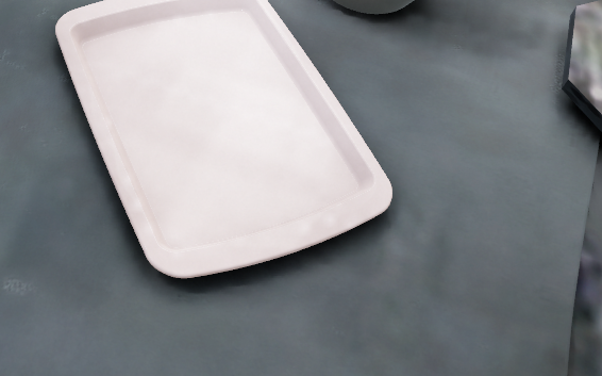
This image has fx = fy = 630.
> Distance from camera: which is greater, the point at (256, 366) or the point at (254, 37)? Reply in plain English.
Comparing the point at (256, 366) with the point at (254, 37), the object at greater depth is the point at (254, 37).
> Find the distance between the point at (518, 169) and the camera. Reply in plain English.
Measured from the camera, the point at (518, 169) is 41.0 cm away.
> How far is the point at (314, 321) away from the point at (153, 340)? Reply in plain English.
The distance separating the point at (314, 321) and the point at (153, 340) is roughly 8.2 cm.
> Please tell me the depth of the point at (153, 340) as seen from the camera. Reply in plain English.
The scene depth at the point at (153, 340) is 30.2 cm.
